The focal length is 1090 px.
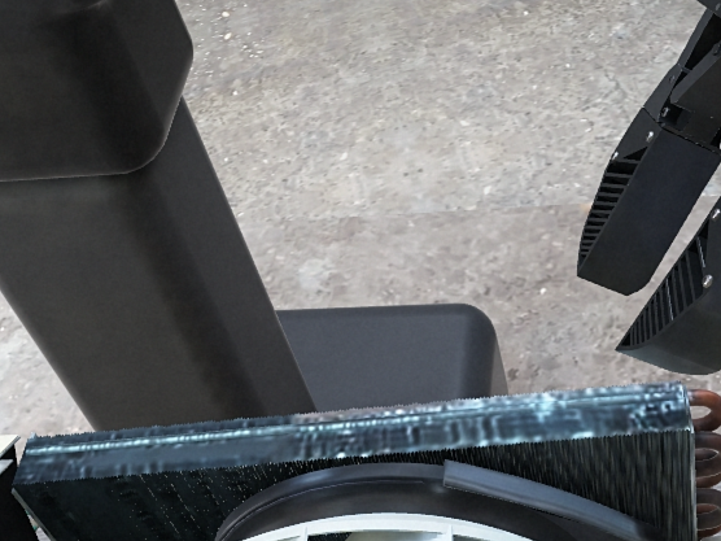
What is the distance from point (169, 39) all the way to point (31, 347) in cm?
122.2

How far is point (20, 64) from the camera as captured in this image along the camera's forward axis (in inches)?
27.87

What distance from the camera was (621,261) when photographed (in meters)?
0.39

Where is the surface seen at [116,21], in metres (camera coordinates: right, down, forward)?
(-0.160, -0.163, 0.719)

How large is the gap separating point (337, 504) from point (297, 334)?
98.2cm

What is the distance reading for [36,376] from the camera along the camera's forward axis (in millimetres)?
1854

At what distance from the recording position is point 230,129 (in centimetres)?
218.5

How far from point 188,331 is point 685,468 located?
53.1cm

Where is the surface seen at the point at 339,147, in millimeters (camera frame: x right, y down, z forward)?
(-40, -234, 2070)

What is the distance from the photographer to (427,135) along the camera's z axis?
2034 millimetres

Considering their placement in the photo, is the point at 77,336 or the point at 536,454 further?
the point at 77,336

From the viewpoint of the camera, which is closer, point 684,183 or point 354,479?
point 684,183

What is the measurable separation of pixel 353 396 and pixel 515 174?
2.326 feet

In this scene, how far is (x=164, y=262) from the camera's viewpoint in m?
0.86

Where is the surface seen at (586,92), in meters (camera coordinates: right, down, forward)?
(0.422, -0.331, 2.011)

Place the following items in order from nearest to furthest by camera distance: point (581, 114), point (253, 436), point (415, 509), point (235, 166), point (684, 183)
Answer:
1. point (684, 183)
2. point (415, 509)
3. point (253, 436)
4. point (581, 114)
5. point (235, 166)

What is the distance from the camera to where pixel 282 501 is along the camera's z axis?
1.541 ft

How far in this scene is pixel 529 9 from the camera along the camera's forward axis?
7.294ft

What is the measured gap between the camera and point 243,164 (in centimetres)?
210.2

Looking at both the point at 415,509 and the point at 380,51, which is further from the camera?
the point at 380,51

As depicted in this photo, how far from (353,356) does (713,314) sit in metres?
1.08

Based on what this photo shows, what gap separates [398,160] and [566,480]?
5.108 feet

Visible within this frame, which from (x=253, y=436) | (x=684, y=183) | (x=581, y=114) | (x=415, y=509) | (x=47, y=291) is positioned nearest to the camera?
(x=684, y=183)
